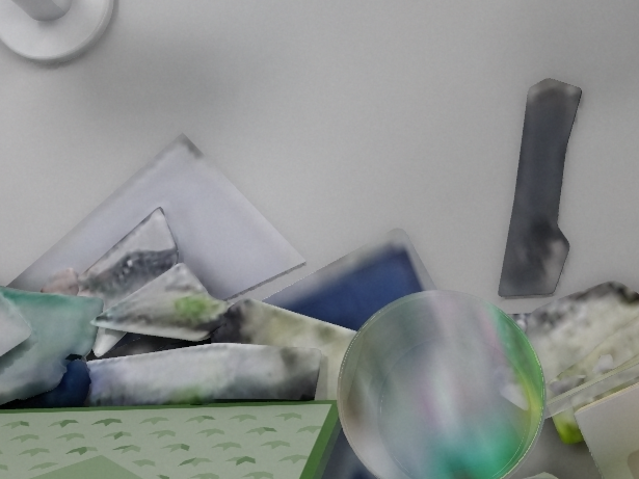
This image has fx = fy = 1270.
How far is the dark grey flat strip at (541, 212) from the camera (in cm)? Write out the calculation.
Real span ≈ 11.7 cm
Endpoints: (530, 294), (561, 82)
Span in the image = √((561 - 530)² + (294 - 82)²) = 214 px
Distance = focal length × real span / span in the image = 1270 × 11.7 / 214 = 69.4 cm
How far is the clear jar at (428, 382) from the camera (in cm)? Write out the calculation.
Real span ≈ 9.1 cm
Endpoints: (366, 320), (516, 470)
Span in the image = √((516 - 366)² + (470 - 320)²) = 212 px
Distance = focal length × real span / span in the image = 1270 × 9.1 / 212 = 54.5 cm
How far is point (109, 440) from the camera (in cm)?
59.5
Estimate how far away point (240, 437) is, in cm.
58.7
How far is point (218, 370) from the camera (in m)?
0.639
